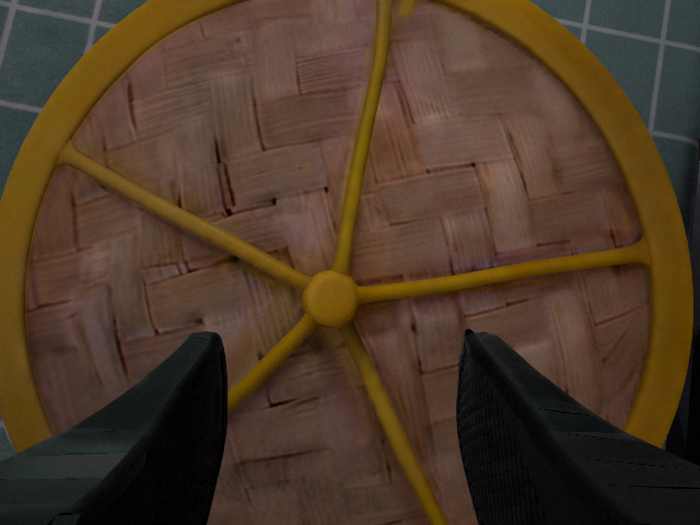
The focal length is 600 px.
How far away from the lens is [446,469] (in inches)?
6.84

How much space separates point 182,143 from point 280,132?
0.095 ft

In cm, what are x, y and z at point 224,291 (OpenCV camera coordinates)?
(-3.5, 0.8, 16.9)

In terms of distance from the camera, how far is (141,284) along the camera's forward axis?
173 millimetres

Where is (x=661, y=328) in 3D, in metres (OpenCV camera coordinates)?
(0.094, 0.020, 0.182)

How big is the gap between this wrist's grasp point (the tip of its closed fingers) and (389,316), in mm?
49

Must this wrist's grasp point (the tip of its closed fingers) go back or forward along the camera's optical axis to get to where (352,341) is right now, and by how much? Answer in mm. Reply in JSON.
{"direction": "forward", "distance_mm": 43}

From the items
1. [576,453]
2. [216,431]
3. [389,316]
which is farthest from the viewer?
[389,316]

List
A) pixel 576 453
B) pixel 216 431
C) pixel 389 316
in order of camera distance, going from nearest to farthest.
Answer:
1. pixel 576 453
2. pixel 216 431
3. pixel 389 316

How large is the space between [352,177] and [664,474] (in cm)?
11.7

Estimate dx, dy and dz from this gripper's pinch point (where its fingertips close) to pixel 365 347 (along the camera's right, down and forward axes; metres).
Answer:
(0.006, 0.002, 0.047)

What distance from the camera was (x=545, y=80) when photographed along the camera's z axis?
0.609ft

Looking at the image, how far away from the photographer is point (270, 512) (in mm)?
175

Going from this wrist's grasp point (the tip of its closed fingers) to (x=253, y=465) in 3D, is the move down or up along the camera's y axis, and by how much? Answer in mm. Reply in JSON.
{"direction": "down", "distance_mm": 36}

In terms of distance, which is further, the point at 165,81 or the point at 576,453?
the point at 165,81

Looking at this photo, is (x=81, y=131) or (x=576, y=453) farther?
(x=81, y=131)

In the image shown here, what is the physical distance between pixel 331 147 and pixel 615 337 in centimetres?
10.2

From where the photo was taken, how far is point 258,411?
0.17 metres

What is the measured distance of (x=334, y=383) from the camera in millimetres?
166

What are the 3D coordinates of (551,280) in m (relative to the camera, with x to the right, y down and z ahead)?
(0.059, 0.005, 0.177)

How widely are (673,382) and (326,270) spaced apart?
0.366ft

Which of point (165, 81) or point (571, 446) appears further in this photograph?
point (165, 81)

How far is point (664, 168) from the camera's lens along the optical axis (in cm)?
18.7

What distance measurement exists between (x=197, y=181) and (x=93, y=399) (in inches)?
2.84

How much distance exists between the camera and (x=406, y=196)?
0.17 m

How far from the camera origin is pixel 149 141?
17.9 centimetres

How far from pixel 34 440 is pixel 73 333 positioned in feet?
0.12
